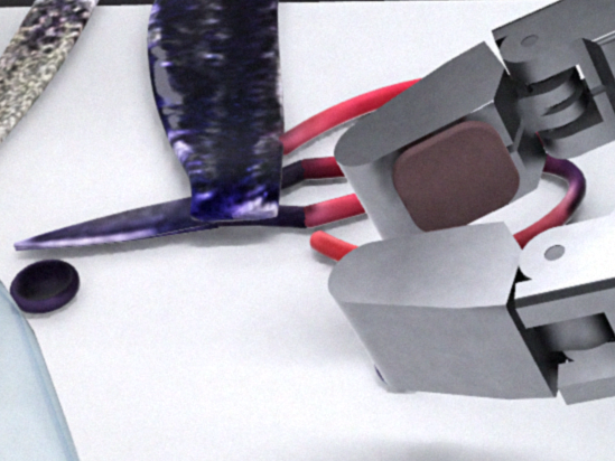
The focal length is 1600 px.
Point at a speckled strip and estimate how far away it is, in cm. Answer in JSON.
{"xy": [49, 10], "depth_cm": 63.6}
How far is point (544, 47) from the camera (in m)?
0.427
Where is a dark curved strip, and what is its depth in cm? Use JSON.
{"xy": [241, 160], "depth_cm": 52.9}
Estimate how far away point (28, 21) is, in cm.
63.2
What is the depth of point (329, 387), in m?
0.461
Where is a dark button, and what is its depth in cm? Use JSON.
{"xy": [37, 283], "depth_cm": 51.0}
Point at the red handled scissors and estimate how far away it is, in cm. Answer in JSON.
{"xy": [173, 210], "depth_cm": 52.4}
